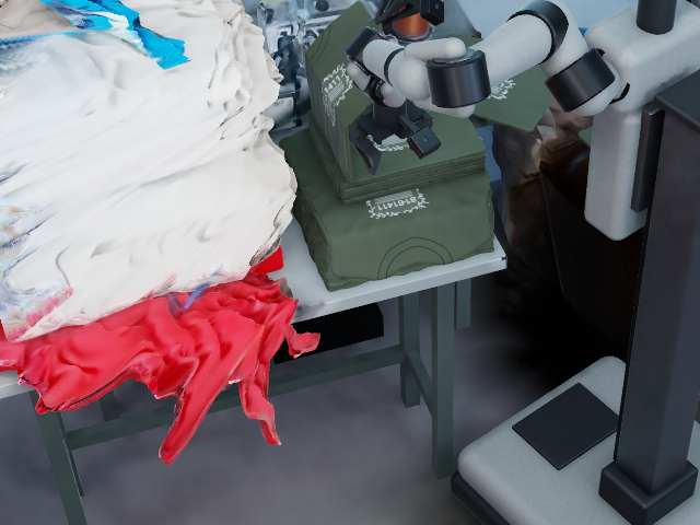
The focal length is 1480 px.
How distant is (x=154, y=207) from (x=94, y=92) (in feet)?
0.861

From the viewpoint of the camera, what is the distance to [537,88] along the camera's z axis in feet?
10.227

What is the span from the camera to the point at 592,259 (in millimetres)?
3392

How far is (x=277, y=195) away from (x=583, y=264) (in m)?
1.092

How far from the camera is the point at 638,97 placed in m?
2.369

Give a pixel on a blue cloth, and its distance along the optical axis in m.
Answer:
(156,45), 2.427 m

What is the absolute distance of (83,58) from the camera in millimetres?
2401

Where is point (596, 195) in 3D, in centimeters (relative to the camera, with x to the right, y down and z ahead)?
(42.5, -11.6, 255.6)

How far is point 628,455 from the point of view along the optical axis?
9.659 feet

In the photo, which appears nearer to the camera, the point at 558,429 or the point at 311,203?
the point at 311,203

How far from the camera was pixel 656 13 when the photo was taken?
2307 mm

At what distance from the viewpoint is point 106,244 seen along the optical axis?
258.4 centimetres

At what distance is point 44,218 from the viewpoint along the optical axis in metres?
2.508

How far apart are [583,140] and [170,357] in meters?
1.148

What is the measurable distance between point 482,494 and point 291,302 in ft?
2.434

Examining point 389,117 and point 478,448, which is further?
point 478,448

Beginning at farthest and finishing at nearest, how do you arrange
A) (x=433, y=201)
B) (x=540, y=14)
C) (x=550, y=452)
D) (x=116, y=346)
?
(x=550, y=452) > (x=433, y=201) > (x=116, y=346) > (x=540, y=14)

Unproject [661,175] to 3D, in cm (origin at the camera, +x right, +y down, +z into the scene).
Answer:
(51.2, -14.3, 244.0)
